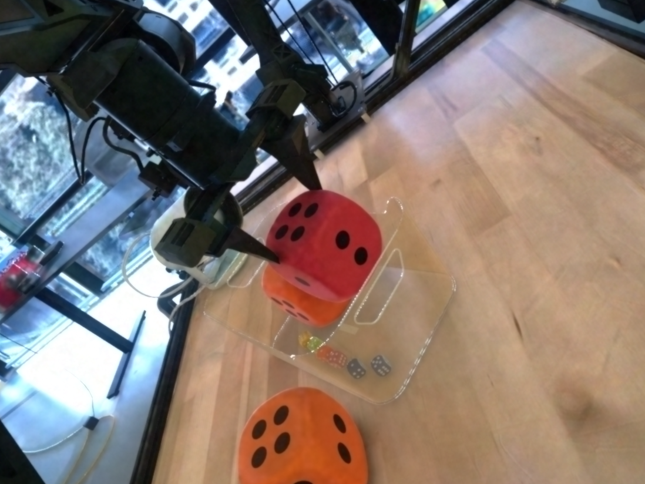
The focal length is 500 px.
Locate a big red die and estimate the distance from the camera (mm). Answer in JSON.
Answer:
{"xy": [311, 248], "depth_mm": 425}

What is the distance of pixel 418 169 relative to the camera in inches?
26.30

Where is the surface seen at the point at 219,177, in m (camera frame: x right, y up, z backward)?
(-0.080, 0.050, -0.380)

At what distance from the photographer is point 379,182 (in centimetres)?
71.4

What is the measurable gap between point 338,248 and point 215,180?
0.12 meters

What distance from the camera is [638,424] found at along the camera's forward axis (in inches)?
12.40

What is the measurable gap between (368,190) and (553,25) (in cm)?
32.7

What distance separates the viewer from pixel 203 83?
43.2 cm

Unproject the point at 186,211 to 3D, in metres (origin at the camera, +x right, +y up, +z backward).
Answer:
(-0.207, 0.046, -0.748)

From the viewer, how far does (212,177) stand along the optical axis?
38.2 cm

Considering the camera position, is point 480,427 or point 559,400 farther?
point 480,427

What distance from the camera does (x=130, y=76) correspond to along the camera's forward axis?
335 millimetres

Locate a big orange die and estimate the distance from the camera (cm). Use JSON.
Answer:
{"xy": [316, 436], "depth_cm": 38.4}

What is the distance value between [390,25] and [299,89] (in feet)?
3.00

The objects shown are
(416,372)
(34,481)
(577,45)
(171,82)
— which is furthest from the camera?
(577,45)

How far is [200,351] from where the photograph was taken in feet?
2.47

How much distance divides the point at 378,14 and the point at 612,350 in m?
1.06

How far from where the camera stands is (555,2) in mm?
695

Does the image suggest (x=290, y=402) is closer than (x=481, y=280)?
Yes
